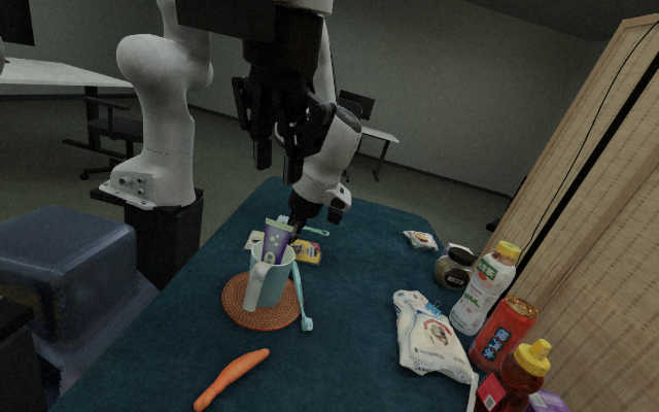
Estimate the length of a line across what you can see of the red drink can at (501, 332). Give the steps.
Real size ≈ 15.3 cm
Edges: (476, 367), (526, 301)
Size in the image = √((526 - 476)² + (367 - 301)²) = 83 px
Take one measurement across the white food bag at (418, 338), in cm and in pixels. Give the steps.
Real size ≈ 10.5 cm
Edges: (398, 340), (455, 335)
Size in the image = √((455 - 398)² + (340 - 335)²) = 57 px
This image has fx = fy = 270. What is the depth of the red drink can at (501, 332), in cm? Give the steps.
Depth = focal length × real size / size in the image = 270 × 15.3 / 83 = 49.8 cm
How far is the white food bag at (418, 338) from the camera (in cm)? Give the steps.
Depth = focal length × real size / size in the image = 270 × 10.5 / 57 = 49.7 cm
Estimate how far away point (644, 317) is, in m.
0.834
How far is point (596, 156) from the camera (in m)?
0.788
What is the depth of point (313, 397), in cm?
39.2
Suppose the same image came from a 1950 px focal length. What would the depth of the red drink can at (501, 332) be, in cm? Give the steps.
Depth = focal length × real size / size in the image = 1950 × 15.3 / 83 = 359.5 cm
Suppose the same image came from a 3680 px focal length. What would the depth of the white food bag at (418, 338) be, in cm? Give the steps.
Depth = focal length × real size / size in the image = 3680 × 10.5 / 57 = 677.9 cm
